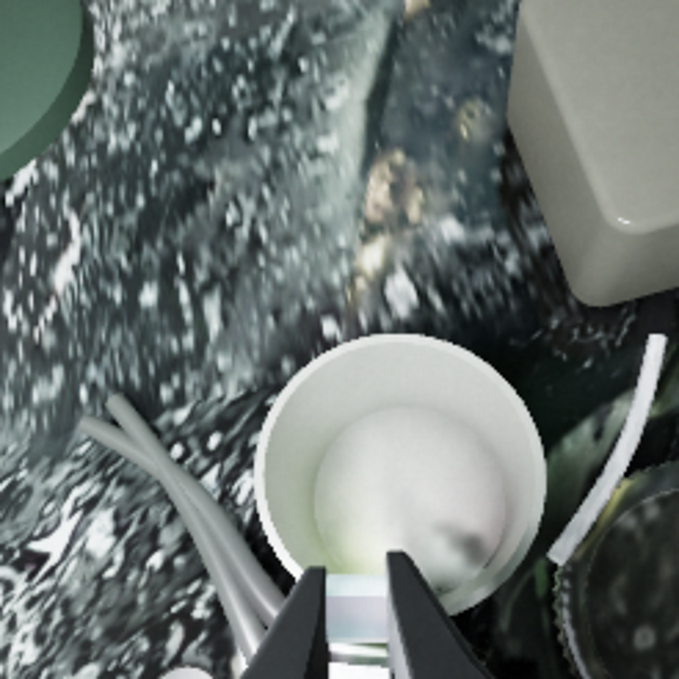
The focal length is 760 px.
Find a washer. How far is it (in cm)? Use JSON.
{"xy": [189, 677], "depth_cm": 20.5}
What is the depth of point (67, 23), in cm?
27.1
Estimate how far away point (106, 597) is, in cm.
21.9
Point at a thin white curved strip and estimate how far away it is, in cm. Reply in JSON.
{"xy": [650, 365], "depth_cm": 20.1}
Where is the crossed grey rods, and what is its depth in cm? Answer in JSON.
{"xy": [241, 581], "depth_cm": 20.2}
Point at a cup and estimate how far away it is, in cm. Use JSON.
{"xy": [478, 481], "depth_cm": 20.5}
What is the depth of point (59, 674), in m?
0.215
